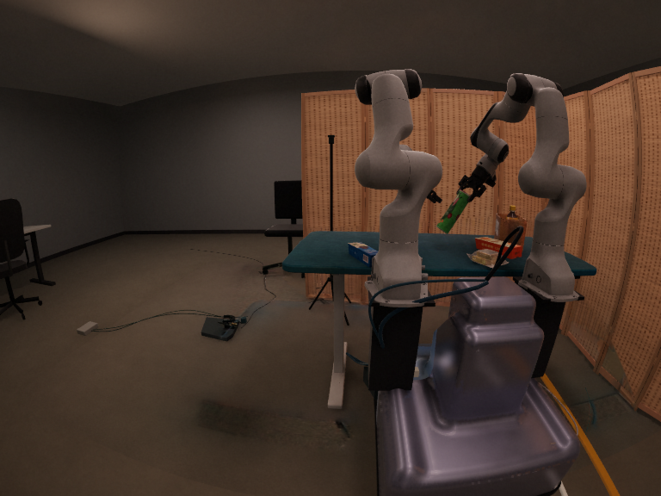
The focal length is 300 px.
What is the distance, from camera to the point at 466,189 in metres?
2.064

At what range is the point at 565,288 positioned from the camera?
691 mm

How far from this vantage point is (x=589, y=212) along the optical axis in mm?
1480

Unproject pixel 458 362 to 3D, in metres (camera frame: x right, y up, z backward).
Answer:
(0.330, -0.294, -0.698)

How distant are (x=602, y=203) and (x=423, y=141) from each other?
1344 mm

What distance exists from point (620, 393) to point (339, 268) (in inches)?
67.90

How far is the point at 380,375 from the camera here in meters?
0.876

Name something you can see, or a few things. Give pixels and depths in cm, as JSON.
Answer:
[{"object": "dark flat box", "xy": [218, 330], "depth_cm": 194.8}, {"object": "packaged food", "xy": [489, 257], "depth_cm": 102.0}, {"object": "blue cookie box", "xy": [363, 250], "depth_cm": 112.0}, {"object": "black tripod", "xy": [331, 192], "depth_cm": 214.9}, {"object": "green chips can", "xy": [454, 211], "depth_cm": 128.0}]

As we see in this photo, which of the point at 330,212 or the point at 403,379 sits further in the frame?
the point at 330,212

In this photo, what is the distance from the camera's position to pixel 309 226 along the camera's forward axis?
2.478 m

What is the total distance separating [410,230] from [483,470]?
26.29 inches

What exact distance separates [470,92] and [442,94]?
0.695 ft

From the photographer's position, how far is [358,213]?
92.85 inches

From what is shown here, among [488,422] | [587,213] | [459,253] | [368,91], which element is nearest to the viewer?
[488,422]

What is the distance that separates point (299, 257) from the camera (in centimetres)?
120.7

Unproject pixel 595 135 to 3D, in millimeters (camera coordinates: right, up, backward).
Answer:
(1707, 724, -1336)

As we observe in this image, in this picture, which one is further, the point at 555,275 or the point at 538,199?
the point at 538,199

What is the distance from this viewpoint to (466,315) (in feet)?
2.355
